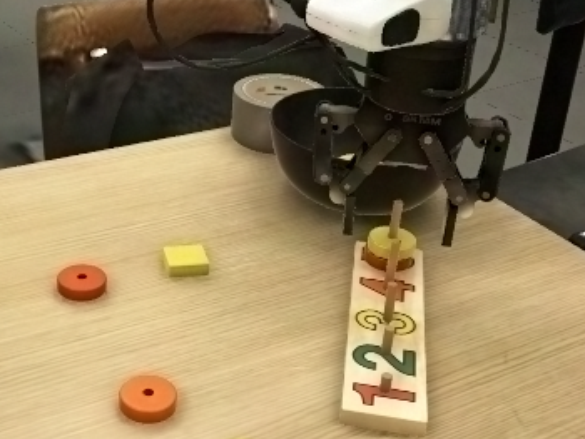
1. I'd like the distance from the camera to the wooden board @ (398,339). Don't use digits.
seventy-four centimetres
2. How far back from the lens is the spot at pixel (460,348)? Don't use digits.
seventy-seven centimetres
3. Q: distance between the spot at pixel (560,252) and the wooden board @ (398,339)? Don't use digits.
twenty-two centimetres
